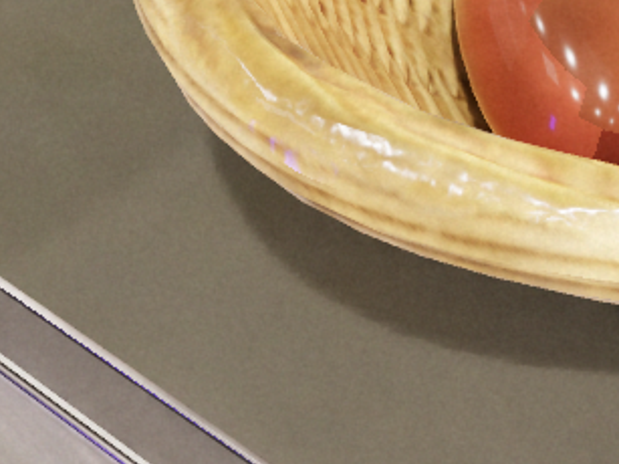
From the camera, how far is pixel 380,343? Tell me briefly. 0.183 m from the camera.
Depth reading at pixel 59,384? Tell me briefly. Roughly 0.222 m.
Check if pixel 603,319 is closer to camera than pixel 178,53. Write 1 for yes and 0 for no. 0
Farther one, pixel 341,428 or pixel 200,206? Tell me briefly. Pixel 200,206, I'd say.
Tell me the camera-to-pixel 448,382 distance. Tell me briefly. 0.178 m.
